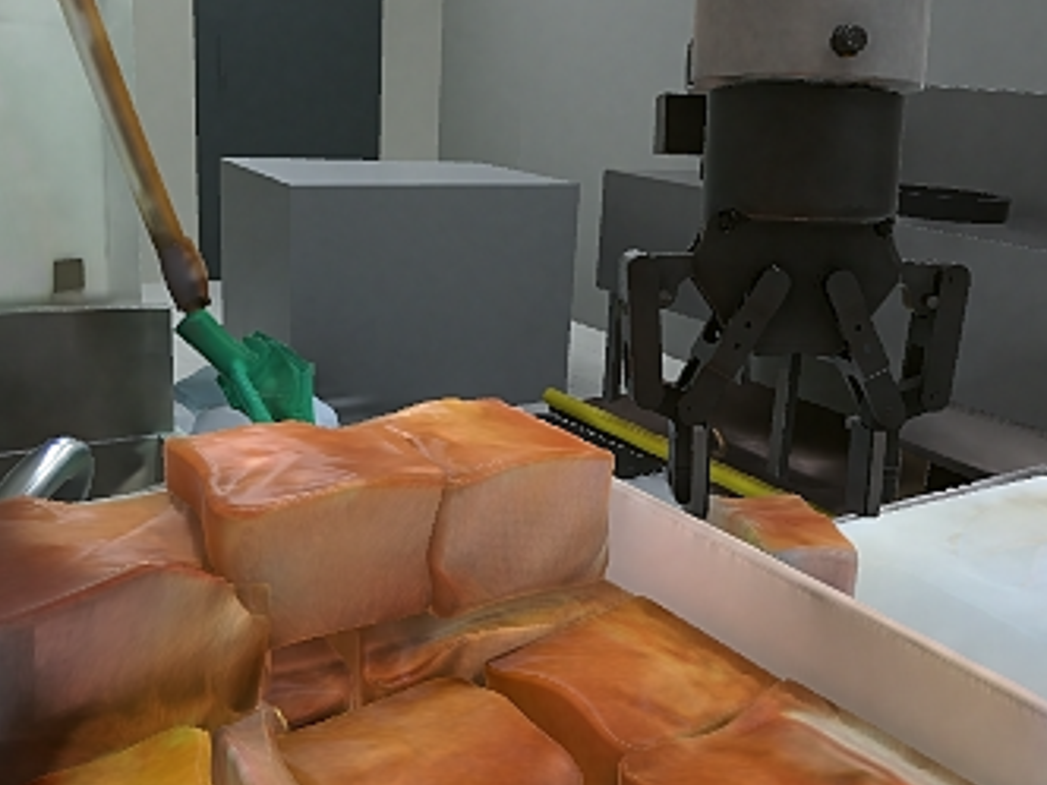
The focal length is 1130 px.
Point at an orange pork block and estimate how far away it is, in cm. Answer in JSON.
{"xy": [320, 546], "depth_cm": 35.2}
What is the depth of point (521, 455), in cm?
39.5
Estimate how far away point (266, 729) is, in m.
0.331
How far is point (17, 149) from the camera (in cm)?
103.4
